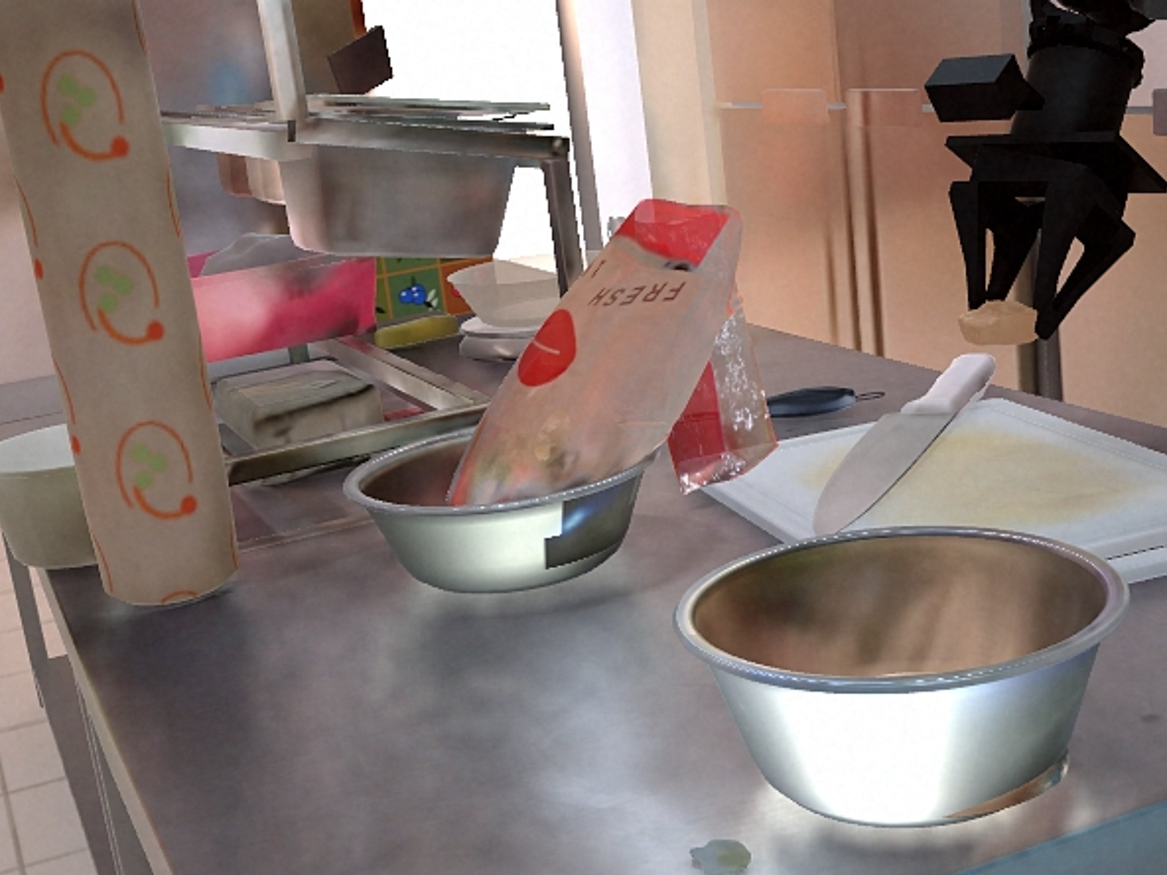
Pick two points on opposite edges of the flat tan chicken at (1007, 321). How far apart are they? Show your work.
Actual span ≈ 4.0 cm
Edge pixels: (958, 324), (1036, 320)
Apparent span = √((1036 − 958)² + (324 − 320)²) = 78 px
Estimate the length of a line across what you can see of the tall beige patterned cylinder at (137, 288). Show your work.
Actual span ≈ 8.6 cm
Edge pixels: (41, 309), (190, 277)
Apparent span = √((190 − 41)² + (309 − 277)²) = 152 px
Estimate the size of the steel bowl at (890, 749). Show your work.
Actual span ≈ 13.9 cm
Edge pixels: (713, 676), (1090, 676)
Apparent span = 1090 − 713 = 377 px
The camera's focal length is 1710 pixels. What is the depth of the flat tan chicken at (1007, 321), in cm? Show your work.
Depth = focal length × actual span ÷ apparent span = 1710 × 4.0 ÷ 78 = 87.7 cm
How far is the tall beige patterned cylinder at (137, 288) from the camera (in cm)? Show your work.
Depth = focal length × actual span ÷ apparent span = 1710 × 8.6 ÷ 152 = 96.8 cm
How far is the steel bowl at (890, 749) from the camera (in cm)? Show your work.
Depth = focal length × actual span ÷ apparent span = 1710 × 13.9 ÷ 377 = 63.0 cm
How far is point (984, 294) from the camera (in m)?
0.93
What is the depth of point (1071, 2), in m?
0.95
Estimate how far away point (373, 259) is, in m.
1.47
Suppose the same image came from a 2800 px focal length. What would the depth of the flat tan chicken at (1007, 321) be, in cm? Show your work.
Depth = focal length × actual span ÷ apparent span = 2800 × 4.0 ÷ 78 = 143.6 cm
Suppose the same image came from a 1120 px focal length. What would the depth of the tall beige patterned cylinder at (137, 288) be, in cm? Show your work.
Depth = focal length × actual span ÷ apparent span = 1120 × 8.6 ÷ 152 = 63.4 cm
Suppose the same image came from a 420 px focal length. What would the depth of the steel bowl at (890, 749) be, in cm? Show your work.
Depth = focal length × actual span ÷ apparent span = 420 × 13.9 ÷ 377 = 15.5 cm
